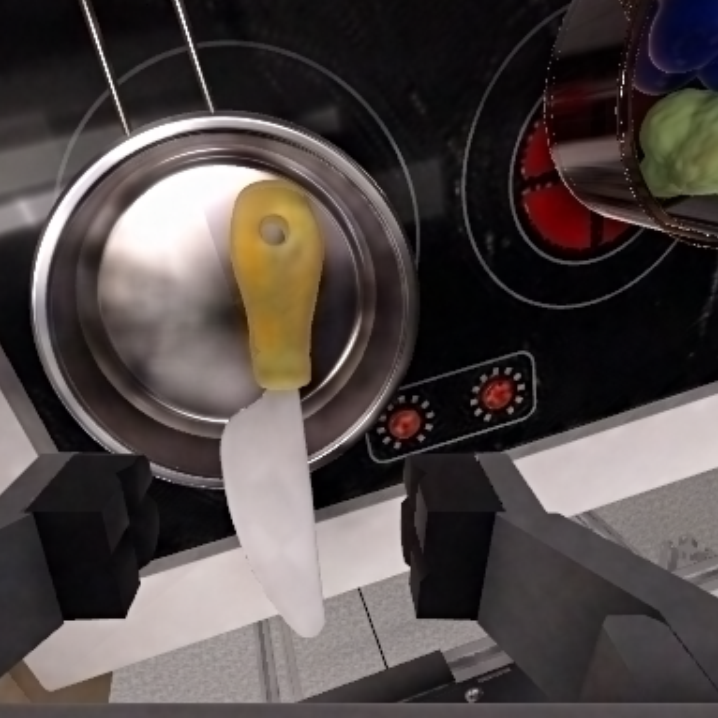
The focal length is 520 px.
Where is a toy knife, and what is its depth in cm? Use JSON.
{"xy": [248, 450], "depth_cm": 14.9}
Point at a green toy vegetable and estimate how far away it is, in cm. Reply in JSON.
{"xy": [681, 158], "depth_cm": 14.3}
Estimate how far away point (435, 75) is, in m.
0.144
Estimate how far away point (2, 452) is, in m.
0.167
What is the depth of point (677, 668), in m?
0.041
